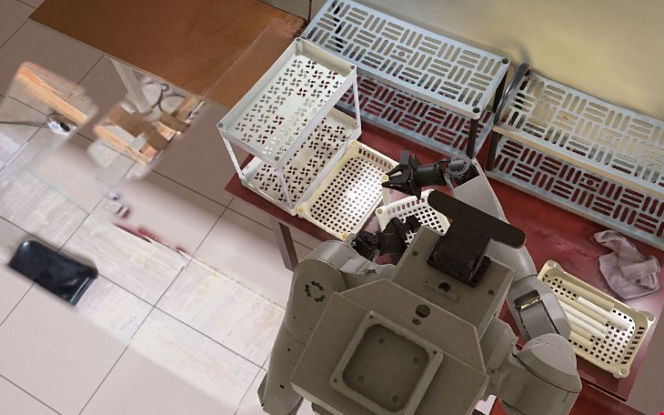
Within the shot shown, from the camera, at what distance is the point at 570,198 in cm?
201.9

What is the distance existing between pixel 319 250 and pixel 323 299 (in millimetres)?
94

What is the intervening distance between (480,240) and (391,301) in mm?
182

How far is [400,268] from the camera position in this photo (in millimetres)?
1245

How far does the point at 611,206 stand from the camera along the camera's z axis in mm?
1996

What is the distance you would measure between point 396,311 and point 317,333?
5.05 inches

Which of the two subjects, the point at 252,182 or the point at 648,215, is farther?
the point at 252,182

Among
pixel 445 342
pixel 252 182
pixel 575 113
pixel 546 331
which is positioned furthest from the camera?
pixel 252 182

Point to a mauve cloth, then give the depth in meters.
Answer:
(621, 272), 1.931 meters

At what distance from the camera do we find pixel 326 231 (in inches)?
80.31

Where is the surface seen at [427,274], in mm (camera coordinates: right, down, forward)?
(165, 116, 1236)

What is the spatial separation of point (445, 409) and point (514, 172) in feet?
3.795

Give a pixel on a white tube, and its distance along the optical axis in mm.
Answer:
(579, 317), 1863 mm

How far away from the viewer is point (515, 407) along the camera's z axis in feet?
3.967

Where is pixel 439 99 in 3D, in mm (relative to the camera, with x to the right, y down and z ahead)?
(291, -291, 1922)

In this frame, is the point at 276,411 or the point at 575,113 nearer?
the point at 276,411

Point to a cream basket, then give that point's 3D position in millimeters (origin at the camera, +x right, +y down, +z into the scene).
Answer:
[306, 207], at (-74, 1, 2106)

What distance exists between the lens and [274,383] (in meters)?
1.521

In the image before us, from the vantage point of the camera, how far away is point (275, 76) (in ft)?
6.633

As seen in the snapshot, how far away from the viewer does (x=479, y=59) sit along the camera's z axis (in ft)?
6.487
